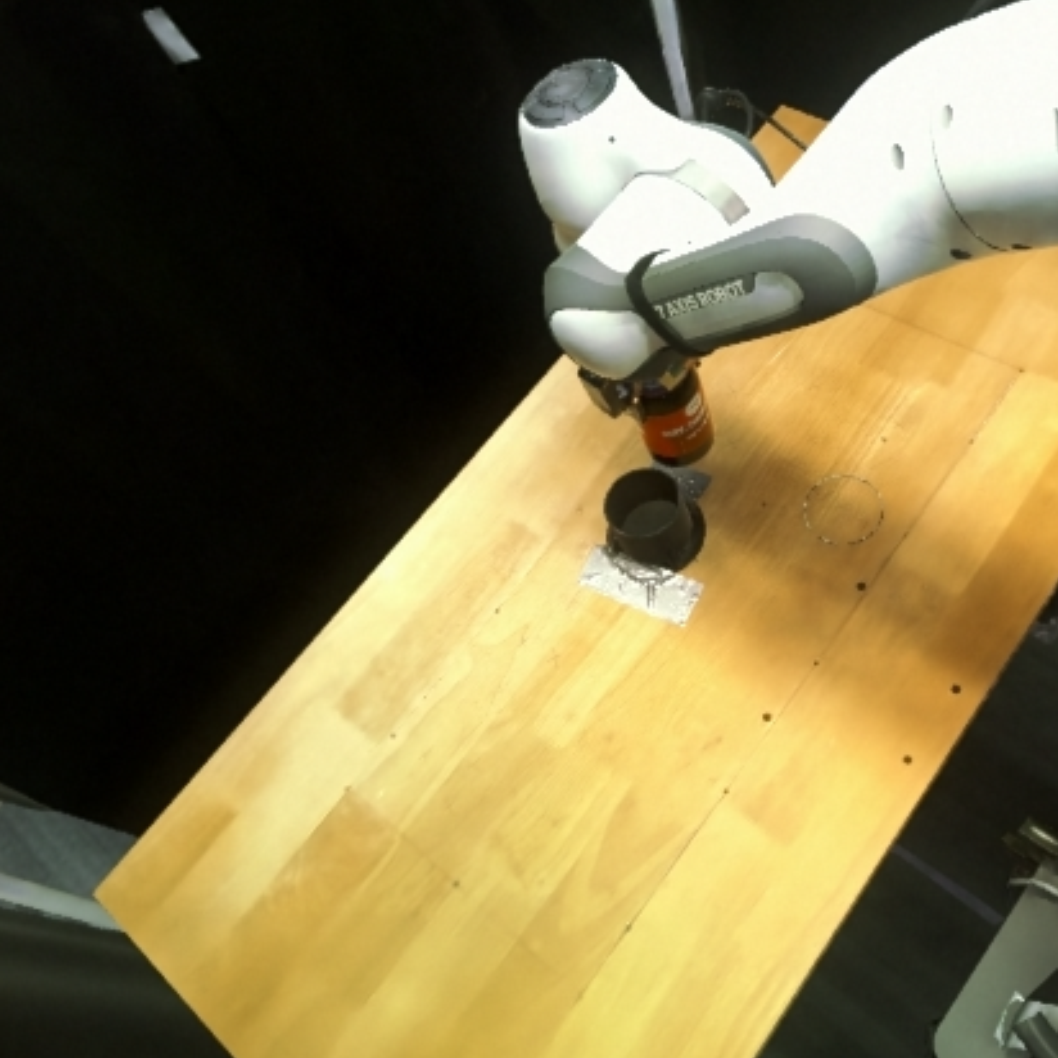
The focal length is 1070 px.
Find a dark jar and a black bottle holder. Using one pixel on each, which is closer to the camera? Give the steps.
Dark jar: at (666, 430), depth: about 98.0 cm
Black bottle holder: at (653, 504), depth: about 112.8 cm
Comparison: 98.0 < 112.8
Answer: dark jar
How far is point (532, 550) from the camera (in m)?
1.133
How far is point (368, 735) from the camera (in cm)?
106.6
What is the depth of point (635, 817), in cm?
97.5
